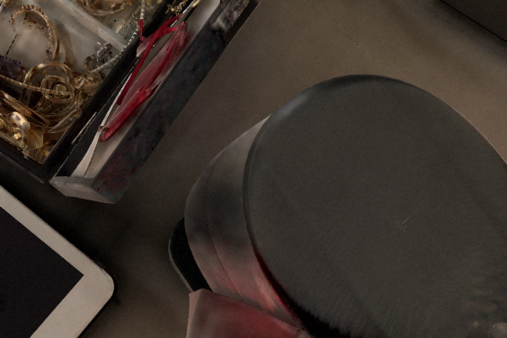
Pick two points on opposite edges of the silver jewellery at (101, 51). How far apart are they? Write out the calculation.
Actual size ≈ 2.1 cm
Endpoints: (84, 63), (112, 45)
Size in pixels = √((112 − 84)² + (63 − 45)²) = 33 px
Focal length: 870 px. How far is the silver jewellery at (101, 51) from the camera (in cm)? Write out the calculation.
Distance = focal length × actual size ÷ size in pixels = 870 × 2.1 ÷ 33 = 55.4 cm
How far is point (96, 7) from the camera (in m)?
0.544
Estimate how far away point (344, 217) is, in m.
0.264
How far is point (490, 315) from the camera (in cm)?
26.3
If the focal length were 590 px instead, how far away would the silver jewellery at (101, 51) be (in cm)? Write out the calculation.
Distance = focal length × actual size ÷ size in pixels = 590 × 2.1 ÷ 33 = 37.5 cm
